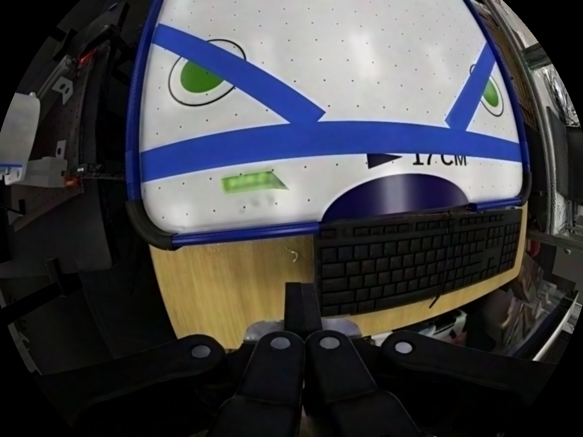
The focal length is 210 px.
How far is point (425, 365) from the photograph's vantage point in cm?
3.1

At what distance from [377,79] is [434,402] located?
21.7 cm

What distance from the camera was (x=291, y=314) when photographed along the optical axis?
0.204 feet

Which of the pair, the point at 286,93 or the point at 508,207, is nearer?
the point at 286,93

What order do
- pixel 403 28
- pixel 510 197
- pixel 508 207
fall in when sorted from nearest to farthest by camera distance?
pixel 403 28 < pixel 510 197 < pixel 508 207

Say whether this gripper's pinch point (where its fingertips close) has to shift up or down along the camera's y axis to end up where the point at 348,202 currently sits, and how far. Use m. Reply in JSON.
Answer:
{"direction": "up", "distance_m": 0.051}

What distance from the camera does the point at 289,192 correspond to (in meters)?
0.161

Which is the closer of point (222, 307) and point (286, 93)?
point (286, 93)

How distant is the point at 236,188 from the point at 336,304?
18.2 cm

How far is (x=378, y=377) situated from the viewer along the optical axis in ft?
0.119

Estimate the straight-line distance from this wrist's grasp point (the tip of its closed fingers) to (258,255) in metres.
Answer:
0.173

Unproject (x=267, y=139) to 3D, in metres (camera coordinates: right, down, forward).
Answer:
(-0.018, -0.062, 0.155)

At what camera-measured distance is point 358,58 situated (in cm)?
14.7

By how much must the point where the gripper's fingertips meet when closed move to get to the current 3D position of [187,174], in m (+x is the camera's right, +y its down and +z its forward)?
(-0.090, -0.075, 0.066)

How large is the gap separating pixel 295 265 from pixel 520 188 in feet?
1.149

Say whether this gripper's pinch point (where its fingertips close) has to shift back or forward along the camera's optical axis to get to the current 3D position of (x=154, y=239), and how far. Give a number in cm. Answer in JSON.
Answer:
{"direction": "forward", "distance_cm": 5.9}

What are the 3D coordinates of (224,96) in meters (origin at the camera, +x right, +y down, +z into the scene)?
(-0.056, -0.103, 0.149)

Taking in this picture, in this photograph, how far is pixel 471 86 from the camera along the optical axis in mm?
150

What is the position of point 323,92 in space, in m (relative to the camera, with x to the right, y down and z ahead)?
(0.027, -0.105, 0.151)

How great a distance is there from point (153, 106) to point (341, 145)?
0.579 feet

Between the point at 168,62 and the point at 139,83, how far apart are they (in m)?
0.036

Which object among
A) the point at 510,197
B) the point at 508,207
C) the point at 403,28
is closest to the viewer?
the point at 403,28

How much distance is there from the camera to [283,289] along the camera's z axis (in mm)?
264

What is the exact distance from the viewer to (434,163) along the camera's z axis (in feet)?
0.529

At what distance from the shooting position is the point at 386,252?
22.9 cm

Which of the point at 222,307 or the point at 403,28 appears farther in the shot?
the point at 222,307

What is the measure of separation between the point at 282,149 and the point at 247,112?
0.141 ft
